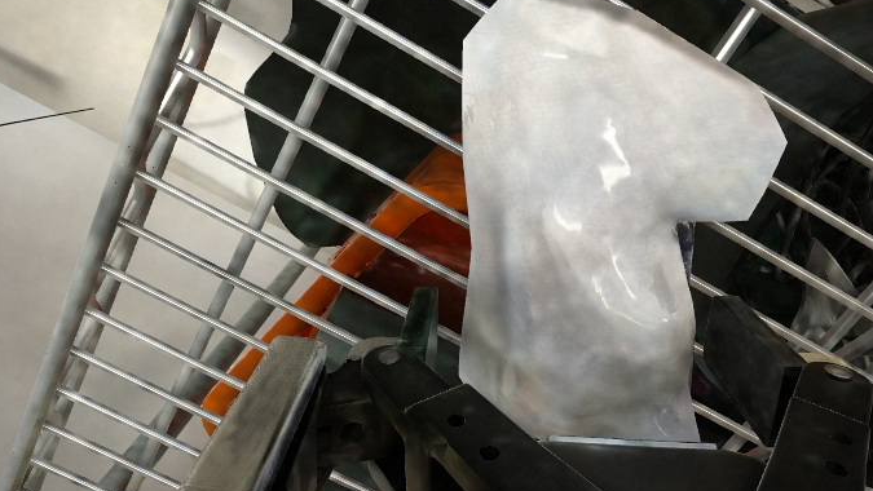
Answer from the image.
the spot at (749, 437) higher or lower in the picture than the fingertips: Lower.
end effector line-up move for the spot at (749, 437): Right 7 centimetres, down 6 centimetres.
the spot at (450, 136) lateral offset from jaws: Left 6 centimetres.
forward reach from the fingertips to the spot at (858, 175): 24 centimetres.
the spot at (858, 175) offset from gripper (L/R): Right 24 centimetres.
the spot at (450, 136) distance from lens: 49 centimetres.
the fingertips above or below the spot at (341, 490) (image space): Above.
